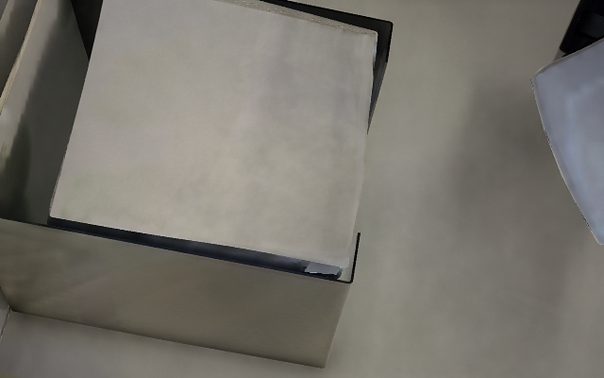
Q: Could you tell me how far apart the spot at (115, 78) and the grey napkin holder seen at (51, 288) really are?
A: Approximately 4.4 in
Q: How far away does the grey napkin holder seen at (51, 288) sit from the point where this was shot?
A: Approximately 18.6 in
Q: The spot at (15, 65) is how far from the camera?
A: Approximately 17.2 in
